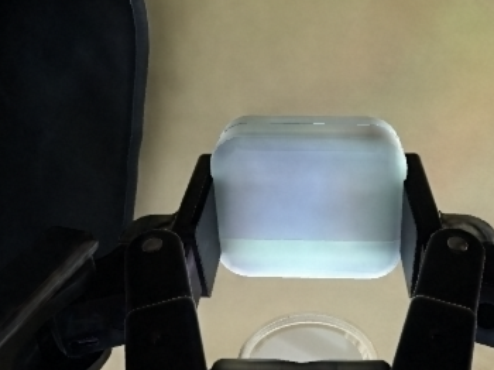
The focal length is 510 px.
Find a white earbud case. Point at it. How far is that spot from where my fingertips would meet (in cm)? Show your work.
Where the fingertips would meet: pixel (310, 173), depth ≈ 15.8 cm
White earbud case: pixel (309, 211), depth ≈ 13.7 cm
Ahead = object depth − fingertip depth = 13.7 − 15.8 = -2.1 cm
Right of the fingertips ≈ 0.0 cm
Down from the fingertips ≈ 0.8 cm
Total distance = √(ahead² + right² + down²) = √((-2.1)² + 0.0² + 0.8²) = 2.2 cm
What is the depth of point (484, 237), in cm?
11.8
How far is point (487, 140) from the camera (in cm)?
18.7
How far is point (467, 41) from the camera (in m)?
0.172
